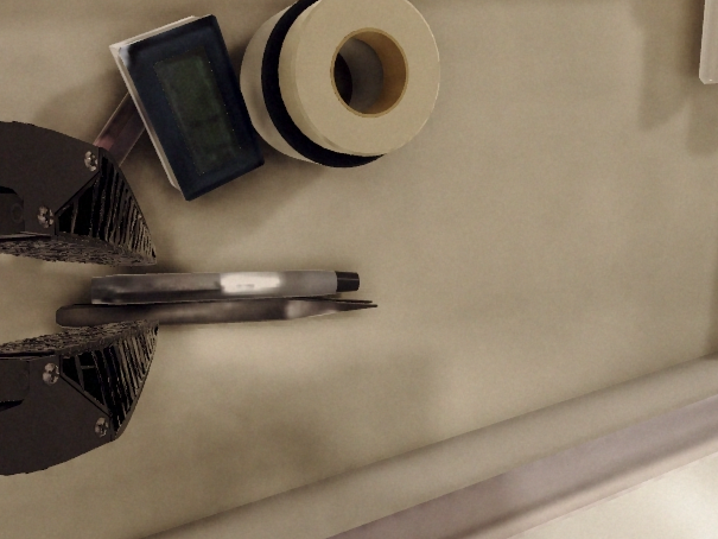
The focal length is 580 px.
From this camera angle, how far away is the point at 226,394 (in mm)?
233

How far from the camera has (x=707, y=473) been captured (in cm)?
14.0

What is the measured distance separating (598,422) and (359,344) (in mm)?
131

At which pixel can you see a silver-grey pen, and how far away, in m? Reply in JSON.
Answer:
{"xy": [285, 287], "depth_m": 0.221}

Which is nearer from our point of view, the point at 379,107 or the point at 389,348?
the point at 379,107

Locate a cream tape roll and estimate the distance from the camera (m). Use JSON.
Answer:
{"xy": [413, 76], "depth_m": 0.176}

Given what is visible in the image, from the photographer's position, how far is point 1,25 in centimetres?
17.7

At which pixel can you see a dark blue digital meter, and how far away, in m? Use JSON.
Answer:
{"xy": [196, 82], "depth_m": 0.177}

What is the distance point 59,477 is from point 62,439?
108 millimetres

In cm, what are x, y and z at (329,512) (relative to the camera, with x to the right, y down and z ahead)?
(-1.2, 10.1, 24.2)

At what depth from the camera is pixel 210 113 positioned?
7.21 inches

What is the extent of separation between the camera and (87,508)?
8.79 inches

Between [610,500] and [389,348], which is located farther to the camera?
[389,348]

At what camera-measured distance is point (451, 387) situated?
0.28 meters

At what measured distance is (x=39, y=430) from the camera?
0.12 m

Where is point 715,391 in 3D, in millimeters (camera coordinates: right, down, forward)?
(186, 64, 304)

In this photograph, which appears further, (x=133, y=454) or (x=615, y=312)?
(x=615, y=312)

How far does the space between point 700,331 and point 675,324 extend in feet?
0.07

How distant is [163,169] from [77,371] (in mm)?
91

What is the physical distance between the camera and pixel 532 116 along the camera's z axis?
0.841 feet
